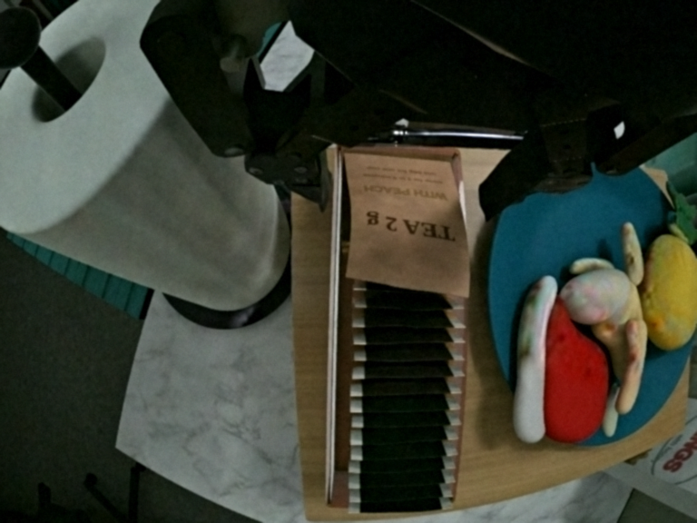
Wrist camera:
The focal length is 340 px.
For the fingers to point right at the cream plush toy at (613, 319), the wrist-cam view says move down.
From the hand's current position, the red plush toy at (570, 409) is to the right.
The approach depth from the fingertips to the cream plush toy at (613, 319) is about 2 centimeters.
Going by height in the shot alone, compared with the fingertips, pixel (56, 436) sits lower.
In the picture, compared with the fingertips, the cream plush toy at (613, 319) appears lower.
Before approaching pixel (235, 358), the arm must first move 16 centimeters left and 12 centimeters down.
